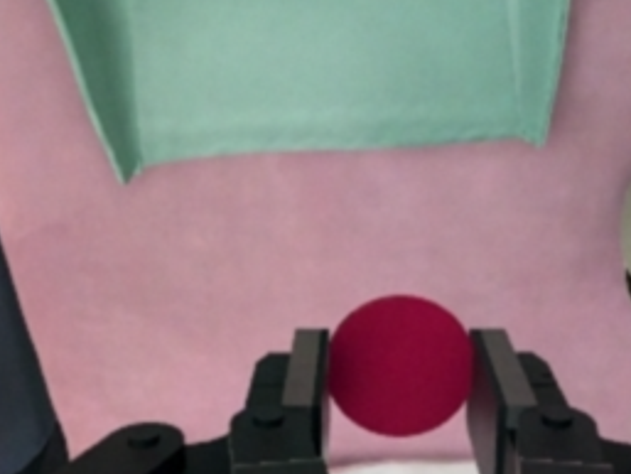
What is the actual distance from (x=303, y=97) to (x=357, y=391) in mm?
135

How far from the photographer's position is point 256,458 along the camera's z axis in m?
0.138

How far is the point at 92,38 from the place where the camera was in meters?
0.278

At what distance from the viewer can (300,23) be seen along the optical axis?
0.285 m

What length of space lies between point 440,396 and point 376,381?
13mm

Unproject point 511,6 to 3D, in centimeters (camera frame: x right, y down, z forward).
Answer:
(5.7, -6.8, 27.9)

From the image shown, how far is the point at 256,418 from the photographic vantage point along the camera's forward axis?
147mm

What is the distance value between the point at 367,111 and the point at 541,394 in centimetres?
15.3

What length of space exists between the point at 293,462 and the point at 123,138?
200 millimetres

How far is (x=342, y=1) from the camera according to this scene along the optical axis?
280 millimetres

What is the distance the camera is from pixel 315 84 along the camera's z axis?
0.297m

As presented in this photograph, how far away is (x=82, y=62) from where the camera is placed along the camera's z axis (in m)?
0.275

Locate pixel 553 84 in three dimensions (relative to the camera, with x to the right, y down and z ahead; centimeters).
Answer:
(7.0, -4.5, 28.0)

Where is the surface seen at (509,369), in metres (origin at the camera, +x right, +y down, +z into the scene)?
(0.034, 0.023, 0.168)

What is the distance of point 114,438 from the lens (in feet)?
0.475

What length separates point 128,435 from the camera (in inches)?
5.60
